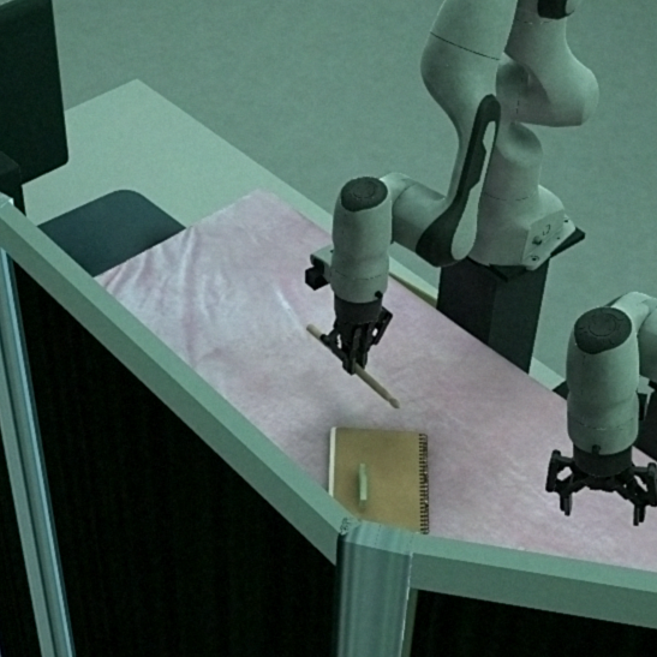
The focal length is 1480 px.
how far away is the spot at pixel column 39, row 284 from the camera in this shot
A. 1.16m
B. 2.30m
C. 0.59m
A
Is the spot at pixel column 316, row 372 further back in the scene than the spot at pixel column 127, row 470?
A. Yes
B. No
A
depth from camera for the spot at pixel column 45, row 340
A. 1.21m
B. 6.86m
C. 3.85m
D. 2.16m
A
